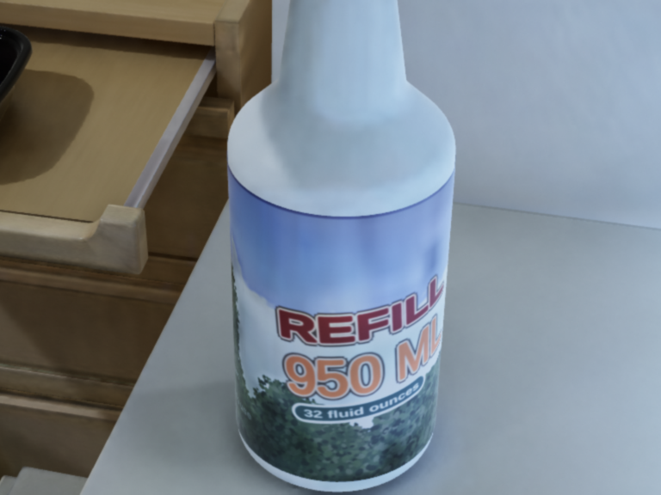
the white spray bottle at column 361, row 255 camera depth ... 0.52 metres
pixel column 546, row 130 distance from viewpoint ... 0.74 metres
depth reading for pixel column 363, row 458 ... 0.58 metres
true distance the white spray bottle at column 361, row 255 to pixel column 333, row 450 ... 0.10 metres
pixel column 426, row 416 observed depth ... 0.59 metres
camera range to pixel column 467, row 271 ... 0.72 metres
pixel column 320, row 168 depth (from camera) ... 0.50 metres
